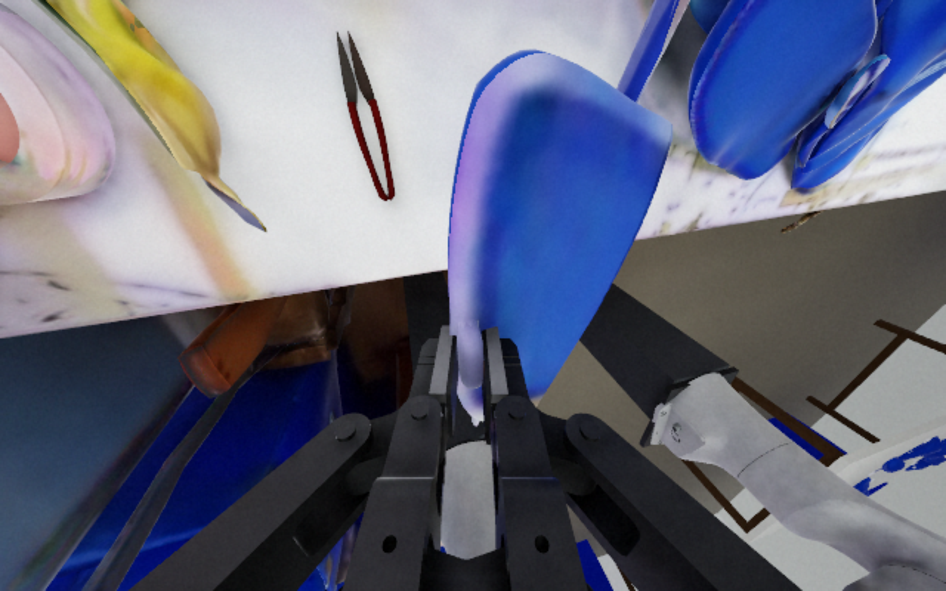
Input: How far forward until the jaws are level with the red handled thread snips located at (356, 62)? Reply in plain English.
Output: Depth-wise, along the approach, the red handled thread snips located at (356, 62) lies in front of the fingers by 16.0 centimetres.
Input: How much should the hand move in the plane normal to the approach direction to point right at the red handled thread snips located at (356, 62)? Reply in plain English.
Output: In the gripper frame, pointing the fingers straight at the red handled thread snips located at (356, 62) calls for a shift of 7.9 centimetres to the left and 12.0 centimetres up.
